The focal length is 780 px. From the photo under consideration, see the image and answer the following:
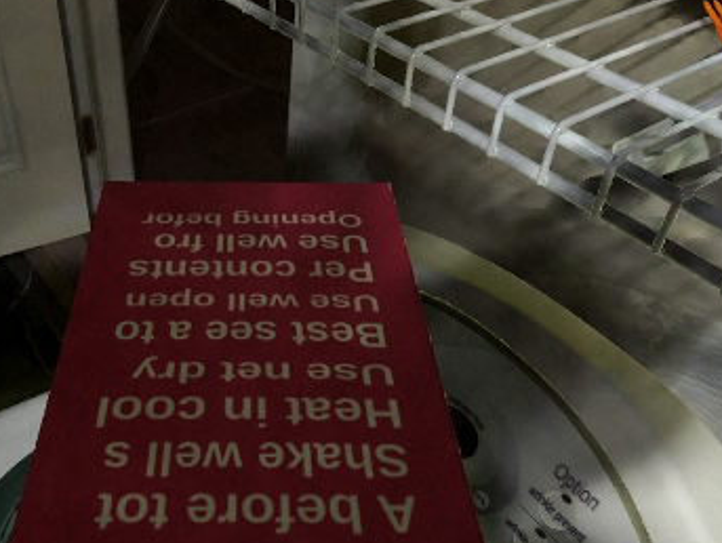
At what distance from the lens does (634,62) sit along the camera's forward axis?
0.64 meters

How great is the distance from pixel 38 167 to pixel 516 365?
1.51 meters

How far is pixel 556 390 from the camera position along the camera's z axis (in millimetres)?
421

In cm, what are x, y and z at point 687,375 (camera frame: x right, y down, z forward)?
(26.8, 8.9, 70.0)

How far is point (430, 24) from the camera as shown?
2.557 feet

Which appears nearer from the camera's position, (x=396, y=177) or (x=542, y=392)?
(x=542, y=392)

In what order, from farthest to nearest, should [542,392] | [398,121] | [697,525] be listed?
[398,121]
[542,392]
[697,525]

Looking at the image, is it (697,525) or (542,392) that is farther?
(542,392)

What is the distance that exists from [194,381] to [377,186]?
75mm

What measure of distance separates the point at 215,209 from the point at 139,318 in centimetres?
3.9

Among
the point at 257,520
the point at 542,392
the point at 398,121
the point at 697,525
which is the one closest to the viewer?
the point at 257,520

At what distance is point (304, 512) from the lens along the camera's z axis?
0.11m

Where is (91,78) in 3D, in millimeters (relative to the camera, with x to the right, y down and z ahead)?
(-601, -430, 1689)

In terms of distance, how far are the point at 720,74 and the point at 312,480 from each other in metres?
0.57

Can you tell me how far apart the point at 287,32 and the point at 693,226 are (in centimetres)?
39.0

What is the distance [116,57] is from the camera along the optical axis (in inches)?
67.07

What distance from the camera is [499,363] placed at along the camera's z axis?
44.2 cm

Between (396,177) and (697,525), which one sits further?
(396,177)

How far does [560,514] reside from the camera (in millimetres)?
412

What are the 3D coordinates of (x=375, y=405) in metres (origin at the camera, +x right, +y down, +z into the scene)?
(0.002, 0.022, 0.127)

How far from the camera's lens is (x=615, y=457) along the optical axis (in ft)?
1.31

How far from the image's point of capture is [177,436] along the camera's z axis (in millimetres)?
116

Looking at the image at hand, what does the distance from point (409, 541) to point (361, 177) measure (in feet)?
2.79
